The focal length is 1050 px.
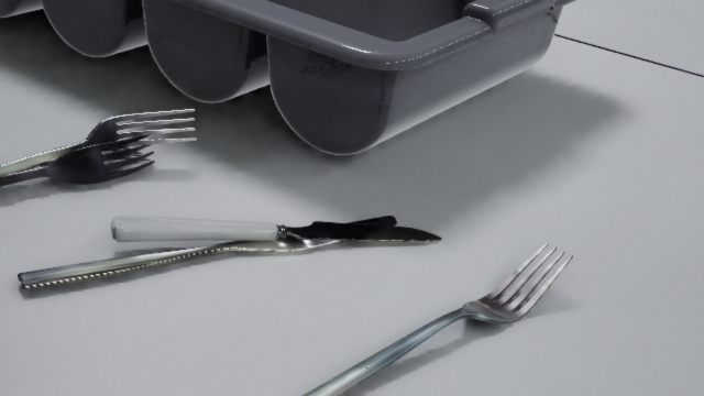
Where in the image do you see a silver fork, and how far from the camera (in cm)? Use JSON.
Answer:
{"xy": [491, 314], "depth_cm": 56.5}

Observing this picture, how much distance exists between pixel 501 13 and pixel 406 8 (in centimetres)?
16.2

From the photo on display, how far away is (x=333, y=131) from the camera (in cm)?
71.6

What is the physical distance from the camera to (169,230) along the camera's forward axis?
23.23 inches

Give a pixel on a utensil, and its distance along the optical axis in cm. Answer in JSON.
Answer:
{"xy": [252, 230], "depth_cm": 60.6}

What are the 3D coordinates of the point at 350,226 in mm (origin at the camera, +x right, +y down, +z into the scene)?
(-1, 17, 636)

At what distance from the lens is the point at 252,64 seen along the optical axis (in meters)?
0.754

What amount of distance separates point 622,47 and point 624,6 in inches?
5.92

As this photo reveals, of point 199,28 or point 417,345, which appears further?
point 199,28

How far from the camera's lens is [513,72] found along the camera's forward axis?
0.840 meters

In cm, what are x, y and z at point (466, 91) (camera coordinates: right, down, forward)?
(8.5, -7.9, 78.0)

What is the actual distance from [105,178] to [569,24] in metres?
0.569

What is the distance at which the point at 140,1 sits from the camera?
0.814 metres

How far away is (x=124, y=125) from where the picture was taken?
0.676 metres

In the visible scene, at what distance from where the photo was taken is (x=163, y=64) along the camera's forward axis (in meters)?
0.796

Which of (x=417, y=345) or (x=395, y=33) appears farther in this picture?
(x=395, y=33)

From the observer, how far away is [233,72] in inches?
29.66

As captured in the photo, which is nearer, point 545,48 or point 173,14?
point 173,14

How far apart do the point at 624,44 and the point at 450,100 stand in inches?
12.94
